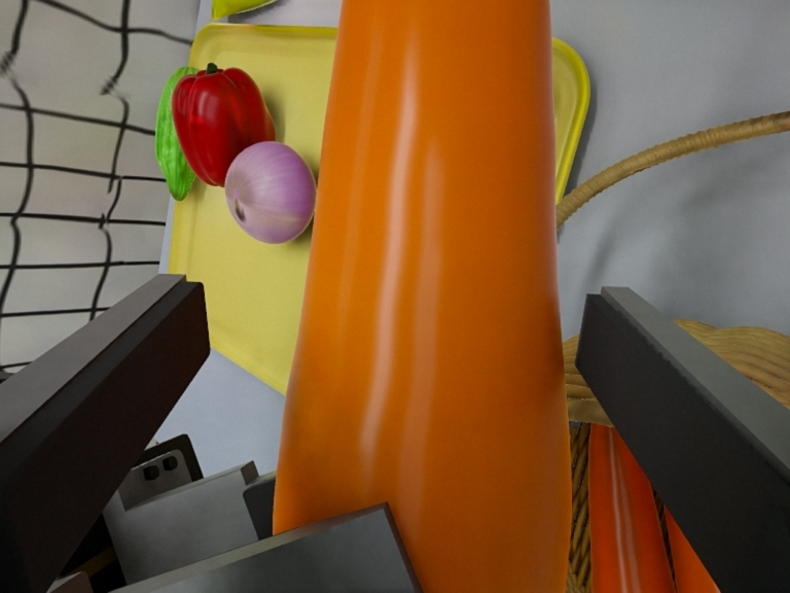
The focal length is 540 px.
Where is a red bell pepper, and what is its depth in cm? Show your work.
Location: (217, 125)
Edge pixels: (179, 144), (264, 101)
Span in the image = sqrt((264 - 179)**2 + (144 - 101)**2) = 95 px
True span ~ 7.9 cm
Depth = focal length * true span / span in the image = 540 * 7.9 / 95 = 44.9 cm
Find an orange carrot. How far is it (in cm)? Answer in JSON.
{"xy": [382, 353], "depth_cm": 6.8}
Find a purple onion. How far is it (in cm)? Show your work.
Location: (260, 172)
Edge pixels: (236, 157), (306, 228)
Span in the image = sqrt((306 - 236)**2 + (228 - 157)**2) = 100 px
True span ~ 7.7 cm
Depth = focal length * true span / span in the image = 540 * 7.7 / 100 = 41.6 cm
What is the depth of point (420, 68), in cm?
6.8
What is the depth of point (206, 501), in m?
0.124
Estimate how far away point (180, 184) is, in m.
0.540
